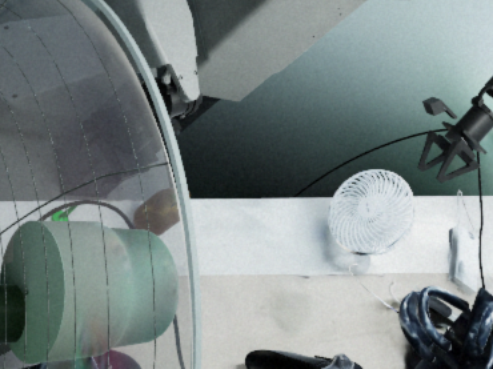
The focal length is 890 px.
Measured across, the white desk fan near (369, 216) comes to 0.22 meters.
